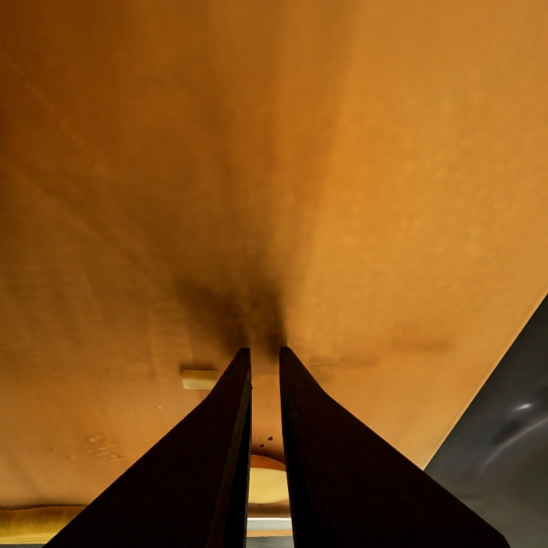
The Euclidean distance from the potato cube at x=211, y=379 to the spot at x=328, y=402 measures 2 inches.
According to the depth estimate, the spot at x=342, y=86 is 3 inches from the camera.
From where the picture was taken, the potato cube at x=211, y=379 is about 5 inches away.
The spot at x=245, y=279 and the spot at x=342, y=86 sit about 2 inches from each other.
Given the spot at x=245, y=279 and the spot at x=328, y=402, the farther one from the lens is the spot at x=245, y=279.
